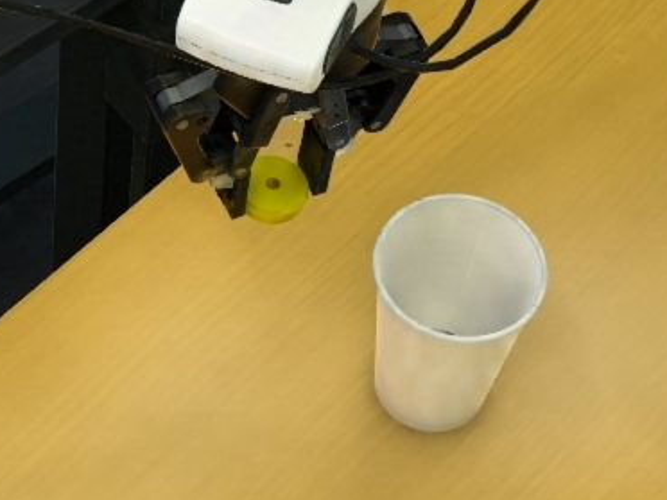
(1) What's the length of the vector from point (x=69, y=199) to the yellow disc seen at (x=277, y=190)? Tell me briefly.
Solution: Roughly 68 cm in a straight line.
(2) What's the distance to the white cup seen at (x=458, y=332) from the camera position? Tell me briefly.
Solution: 133 cm.
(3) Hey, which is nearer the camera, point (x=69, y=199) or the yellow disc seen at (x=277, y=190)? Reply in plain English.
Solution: The yellow disc seen at (x=277, y=190), by the look of it.
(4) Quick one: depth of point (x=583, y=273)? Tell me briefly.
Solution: 137 cm, roughly.
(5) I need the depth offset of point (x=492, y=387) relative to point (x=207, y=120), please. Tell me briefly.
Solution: by 18 cm
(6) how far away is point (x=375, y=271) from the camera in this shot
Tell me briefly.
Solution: Close to 122 cm.
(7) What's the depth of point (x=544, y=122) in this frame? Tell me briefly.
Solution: Depth: 143 cm.
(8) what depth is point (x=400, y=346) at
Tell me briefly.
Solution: Around 124 cm.
